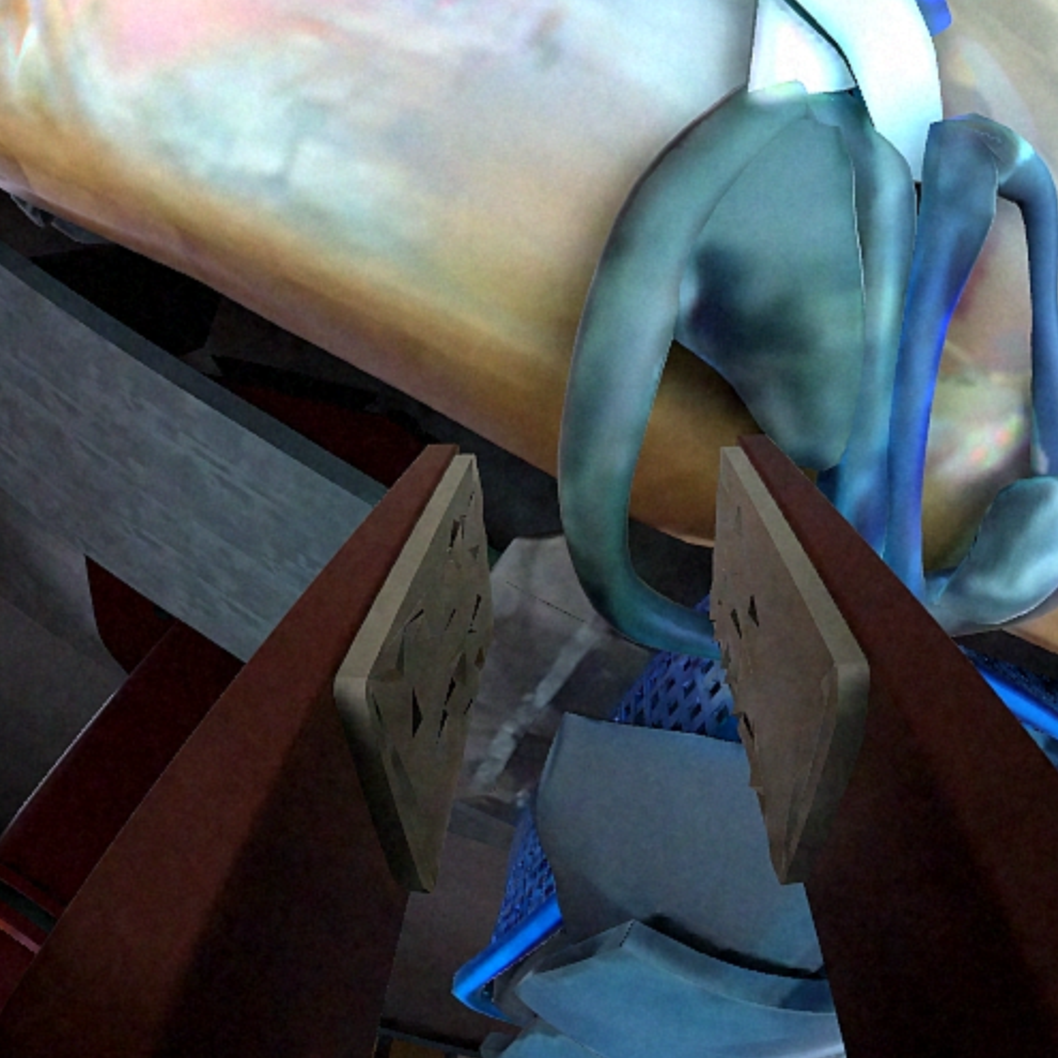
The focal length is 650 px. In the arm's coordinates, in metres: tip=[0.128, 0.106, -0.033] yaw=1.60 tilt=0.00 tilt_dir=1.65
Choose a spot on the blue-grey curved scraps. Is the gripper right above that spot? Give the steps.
Blue-grey curved scraps: at (655, 1027)
Going straight down, the gripper lands at: (599, 494)
Offset right in the picture ~ 0.021 m
Offset up in the picture ~ -0.269 m
Picture right, in the arm's axes = (cos(yaw), sin(yaw)) = (cos(1.60), sin(1.60)) = (-0.029, 1.000)
Picture up, in the arm's axes = (-sin(yaw), cos(yaw)) = (-1.000, -0.029)
Move = offset right * picture right + offset up * picture up = 0.021 * (-0.029, 1.000) + (-0.269) * (-1.000, -0.029) = (0.268, 0.029) m
New position = tip + move = (0.128, 0.106) + (0.268, 0.029) = (0.396, 0.135) m
Length of the move = sqrt(0.268**2 + 0.029**2) = 0.270 m
Lined up (within 0.02 m)? 0.270 >= 0.02, so no
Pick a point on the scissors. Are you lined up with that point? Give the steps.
Scissors: at (804, 253)
Going straight down, the gripper lands at: (599, 494)
Offset right in the picture ~ 0.026 m
Offset up in the picture ~ 0.031 m
Picture right, in the arm's axes = (cos(yaw), sin(yaw)) = (cos(1.60), sin(1.60)) = (-0.029, 1.000)
Picture up, in the arm's axes = (-sin(yaw), cos(yaw)) = (-1.000, -0.029)
Move = offset right * picture right + offset up * picture up = 0.026 * (-0.029, 1.000) + 0.031 * (-1.000, -0.029) = (-0.032, 0.025) m
New position = tip + move = (0.128, 0.106) + (-0.032, 0.025) = (0.096, 0.131) m
Length of the move = sqrt((-0.032)**2 + 0.025**2) = 0.041 m
Lined up (within 0.02 m)? 0.041 >= 0.02, so no
